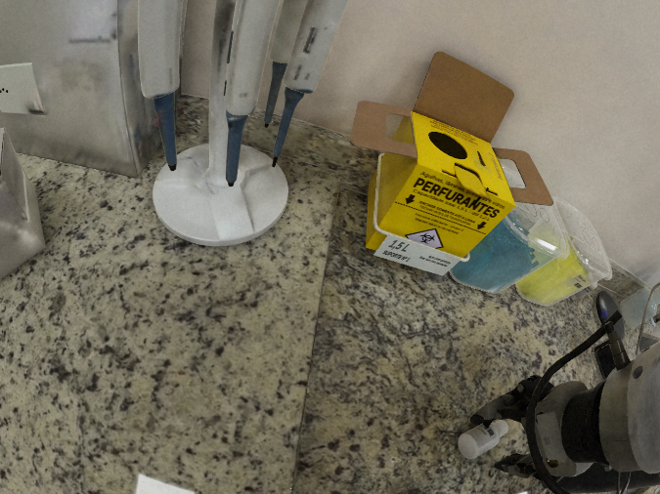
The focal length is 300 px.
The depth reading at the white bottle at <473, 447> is 238 millimetres.
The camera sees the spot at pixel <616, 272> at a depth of 486 millimetres.
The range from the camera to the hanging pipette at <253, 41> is 139 millimetres.
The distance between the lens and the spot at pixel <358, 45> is 287 millimetres.
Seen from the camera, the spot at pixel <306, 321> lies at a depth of 281 millimetres.
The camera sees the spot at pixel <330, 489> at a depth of 212 millimetres.
